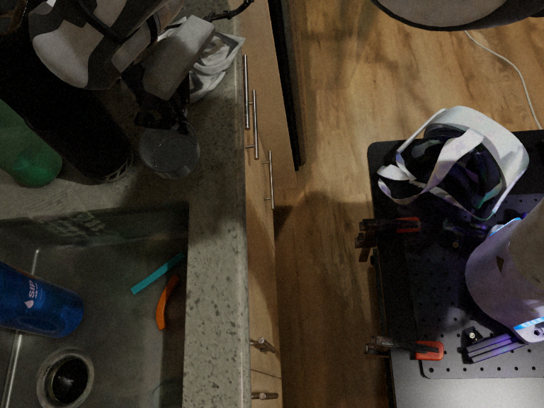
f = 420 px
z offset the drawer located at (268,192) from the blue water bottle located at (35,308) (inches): 30.2
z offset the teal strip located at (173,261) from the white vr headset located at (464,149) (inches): 5.3
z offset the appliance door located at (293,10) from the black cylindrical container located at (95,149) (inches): 15.8
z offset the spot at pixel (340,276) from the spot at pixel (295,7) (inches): 17.2
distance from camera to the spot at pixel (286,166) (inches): 60.3
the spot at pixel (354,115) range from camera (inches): 70.5
